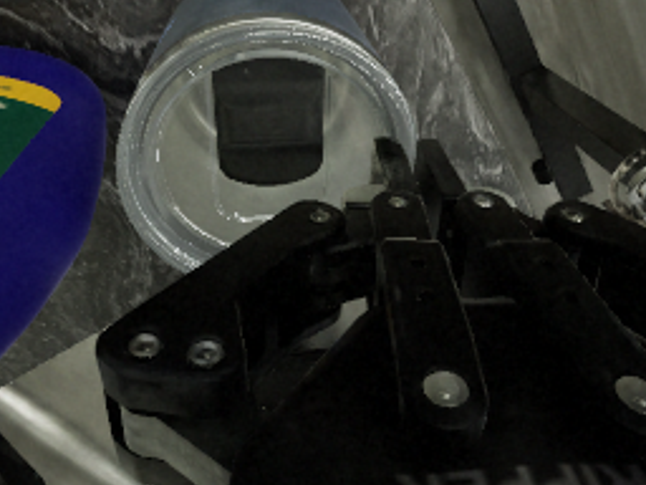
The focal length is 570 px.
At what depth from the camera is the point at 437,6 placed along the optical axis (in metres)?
1.082

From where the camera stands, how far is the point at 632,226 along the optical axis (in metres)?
0.121

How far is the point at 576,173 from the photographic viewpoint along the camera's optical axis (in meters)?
1.197

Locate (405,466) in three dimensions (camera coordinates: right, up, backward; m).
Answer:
(0.010, -0.027, -0.076)

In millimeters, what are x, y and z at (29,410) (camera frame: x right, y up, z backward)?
(-278, -151, -554)

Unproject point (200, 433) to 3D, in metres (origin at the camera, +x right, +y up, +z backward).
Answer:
(-0.018, -0.027, -0.087)

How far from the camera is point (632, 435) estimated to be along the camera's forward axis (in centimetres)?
7.6

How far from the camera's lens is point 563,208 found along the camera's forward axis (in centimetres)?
12.8

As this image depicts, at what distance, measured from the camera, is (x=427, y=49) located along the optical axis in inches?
10.11

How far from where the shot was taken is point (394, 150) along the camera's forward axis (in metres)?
0.158

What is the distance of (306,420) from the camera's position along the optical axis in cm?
8.1

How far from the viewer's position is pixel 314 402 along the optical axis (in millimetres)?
84
